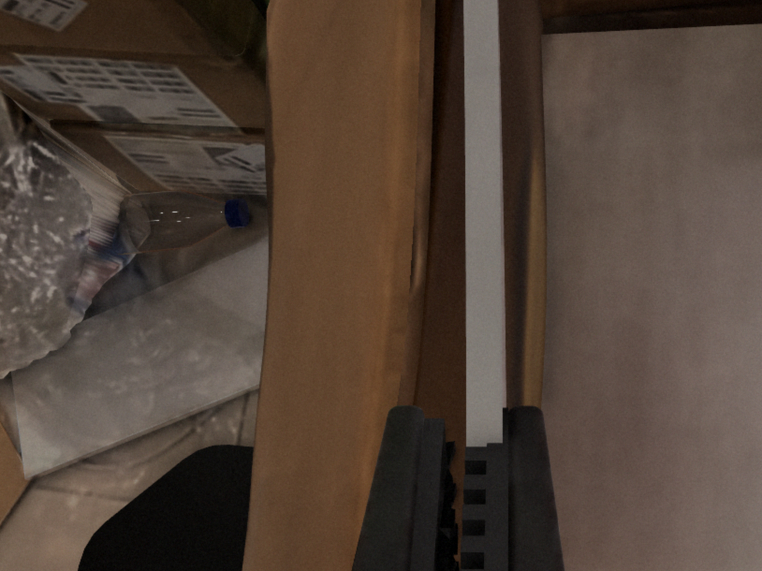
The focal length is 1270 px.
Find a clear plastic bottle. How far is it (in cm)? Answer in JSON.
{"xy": [168, 208], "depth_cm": 135.9}
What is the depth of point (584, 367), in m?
0.418
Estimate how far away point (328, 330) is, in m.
0.301
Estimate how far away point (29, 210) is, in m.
1.293
